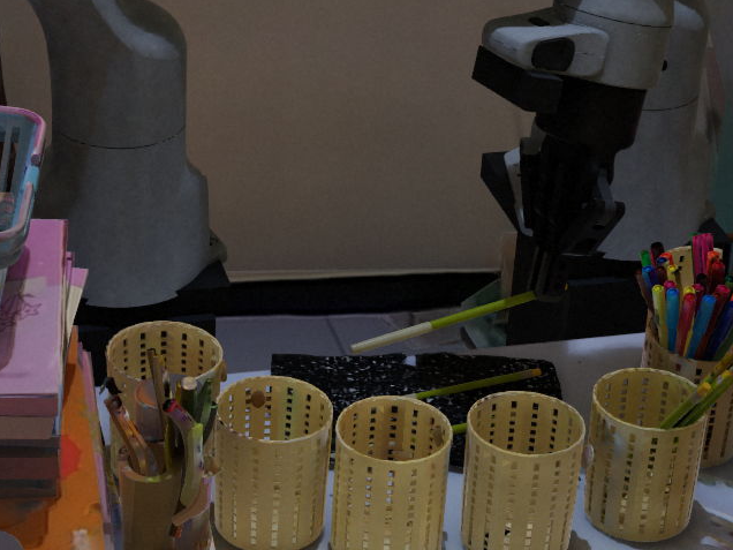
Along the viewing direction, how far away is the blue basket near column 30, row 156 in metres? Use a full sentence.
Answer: In this image, the depth of the blue basket near column 30, row 156 is roughly 1.46 metres.
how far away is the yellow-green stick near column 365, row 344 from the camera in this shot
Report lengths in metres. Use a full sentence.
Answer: The yellow-green stick near column 365, row 344 appears at a camera distance of 1.59 metres.
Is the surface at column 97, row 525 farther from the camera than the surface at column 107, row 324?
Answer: No.
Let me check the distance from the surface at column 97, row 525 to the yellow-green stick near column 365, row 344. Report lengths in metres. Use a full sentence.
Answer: Between the surface at column 97, row 525 and the yellow-green stick near column 365, row 344, the distance is 0.25 metres.
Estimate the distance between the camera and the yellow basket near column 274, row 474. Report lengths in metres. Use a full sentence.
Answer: Measured from the camera, the yellow basket near column 274, row 474 is 1.52 metres away.
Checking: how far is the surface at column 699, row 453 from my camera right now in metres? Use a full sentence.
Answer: The surface at column 699, row 453 has a depth from the camera of 1.58 metres.
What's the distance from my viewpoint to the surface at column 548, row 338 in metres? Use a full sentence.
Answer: In this image, the depth of the surface at column 548, row 338 is roughly 1.99 metres.
